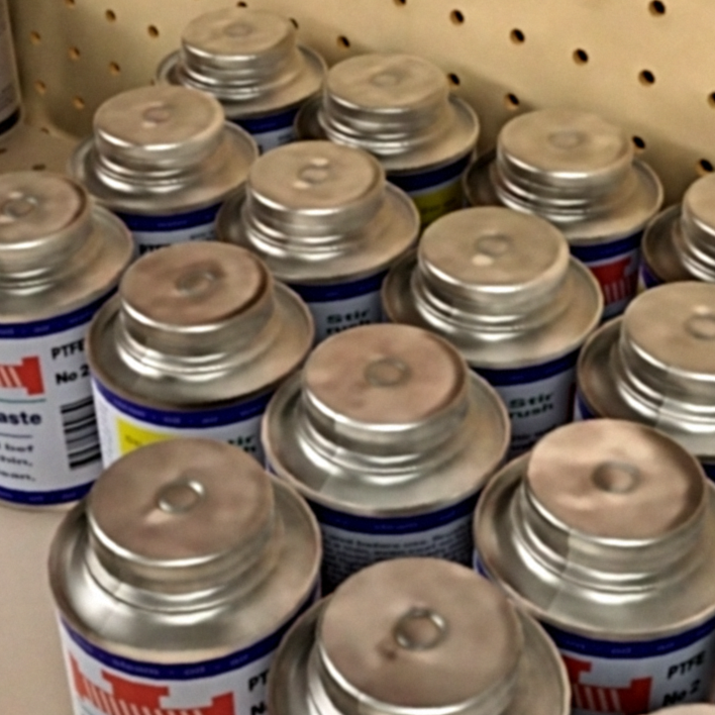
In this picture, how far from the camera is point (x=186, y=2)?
61.5cm
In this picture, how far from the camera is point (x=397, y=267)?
46.1cm
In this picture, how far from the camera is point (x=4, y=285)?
44.6cm
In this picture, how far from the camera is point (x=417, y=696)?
30.9cm
